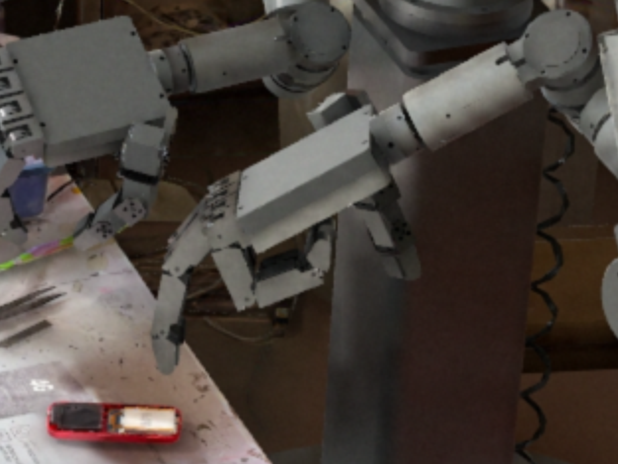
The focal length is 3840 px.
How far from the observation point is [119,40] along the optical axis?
3448 millimetres

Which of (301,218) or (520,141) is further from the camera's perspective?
(520,141)

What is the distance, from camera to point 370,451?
352.1 centimetres

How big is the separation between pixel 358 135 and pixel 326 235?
83mm

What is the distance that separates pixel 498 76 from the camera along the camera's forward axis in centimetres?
299.3

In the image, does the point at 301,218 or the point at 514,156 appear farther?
the point at 514,156

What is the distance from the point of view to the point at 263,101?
17.061 feet

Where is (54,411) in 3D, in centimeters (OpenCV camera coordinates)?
(-21.7, 15.3, 326.2)

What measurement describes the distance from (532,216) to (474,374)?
16.6 centimetres

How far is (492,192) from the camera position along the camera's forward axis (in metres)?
3.391

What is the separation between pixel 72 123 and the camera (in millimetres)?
3384

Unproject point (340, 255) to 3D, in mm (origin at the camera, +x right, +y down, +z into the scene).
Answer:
(29, 22, 3515)

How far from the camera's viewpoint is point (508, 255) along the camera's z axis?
3.435m

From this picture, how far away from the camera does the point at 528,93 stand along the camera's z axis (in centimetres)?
300.1

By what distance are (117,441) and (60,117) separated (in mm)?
318

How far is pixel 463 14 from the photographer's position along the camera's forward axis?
10.794 feet

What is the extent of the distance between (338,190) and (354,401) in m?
0.585

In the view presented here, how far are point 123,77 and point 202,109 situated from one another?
1.769 meters

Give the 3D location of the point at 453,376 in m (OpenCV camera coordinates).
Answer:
(0.131, 0.131, 3.482)

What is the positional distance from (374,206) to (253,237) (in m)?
0.157
